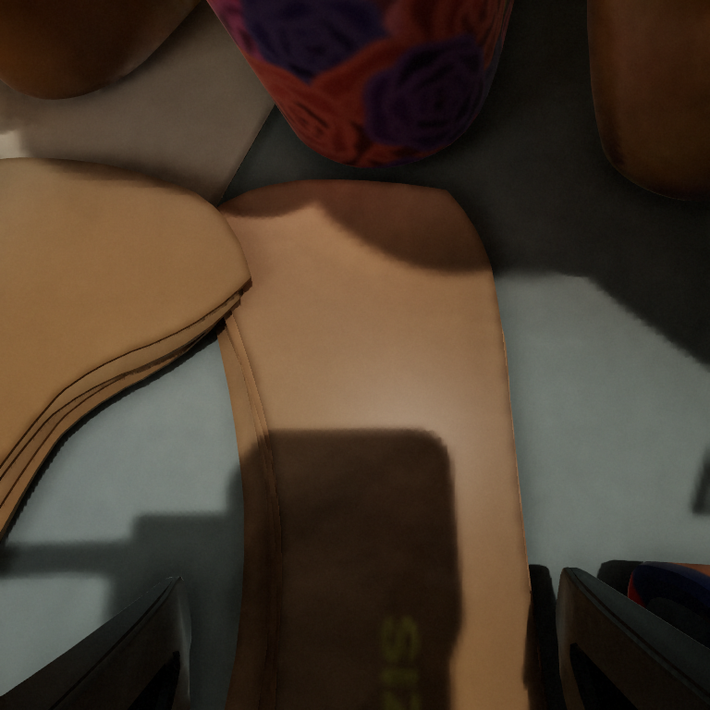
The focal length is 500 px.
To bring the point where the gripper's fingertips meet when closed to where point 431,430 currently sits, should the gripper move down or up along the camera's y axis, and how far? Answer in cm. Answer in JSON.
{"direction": "up", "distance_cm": 3.0}

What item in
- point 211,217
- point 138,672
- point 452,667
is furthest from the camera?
point 211,217

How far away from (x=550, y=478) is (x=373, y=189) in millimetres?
79

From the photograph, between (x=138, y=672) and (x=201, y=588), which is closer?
(x=138, y=672)

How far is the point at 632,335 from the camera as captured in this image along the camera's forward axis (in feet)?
0.389

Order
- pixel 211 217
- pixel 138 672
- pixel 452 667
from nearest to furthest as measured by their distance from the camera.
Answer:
pixel 138 672 < pixel 452 667 < pixel 211 217

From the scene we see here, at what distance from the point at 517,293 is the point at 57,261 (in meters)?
0.108

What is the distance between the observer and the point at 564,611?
88 millimetres

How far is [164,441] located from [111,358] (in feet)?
0.071

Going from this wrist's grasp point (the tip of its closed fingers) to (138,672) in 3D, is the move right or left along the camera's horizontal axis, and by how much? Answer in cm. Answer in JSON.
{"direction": "left", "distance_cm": 3.4}

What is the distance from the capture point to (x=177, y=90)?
5.32 inches

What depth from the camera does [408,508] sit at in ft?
0.333

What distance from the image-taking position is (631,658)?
66 millimetres

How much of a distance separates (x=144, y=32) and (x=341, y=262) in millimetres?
83

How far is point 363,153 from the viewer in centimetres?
11.7

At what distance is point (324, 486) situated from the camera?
0.336 feet

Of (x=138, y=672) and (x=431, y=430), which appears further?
(x=431, y=430)

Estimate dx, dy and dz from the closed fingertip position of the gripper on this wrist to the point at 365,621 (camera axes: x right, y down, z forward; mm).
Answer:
(-1, 5, 4)

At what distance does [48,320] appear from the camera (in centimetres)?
11.1

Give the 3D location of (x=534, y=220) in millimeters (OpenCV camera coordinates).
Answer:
(46, -34, 127)

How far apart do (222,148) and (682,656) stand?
13.7 centimetres

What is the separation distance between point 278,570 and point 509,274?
0.086 meters

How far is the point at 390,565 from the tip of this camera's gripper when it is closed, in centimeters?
0.9

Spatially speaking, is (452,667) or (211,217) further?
(211,217)

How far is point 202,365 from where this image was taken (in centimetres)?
11.6

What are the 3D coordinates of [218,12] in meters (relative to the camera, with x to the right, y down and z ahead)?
(-0.025, -0.063, 0.091)

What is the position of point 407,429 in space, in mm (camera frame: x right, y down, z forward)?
(11, 16, 106)
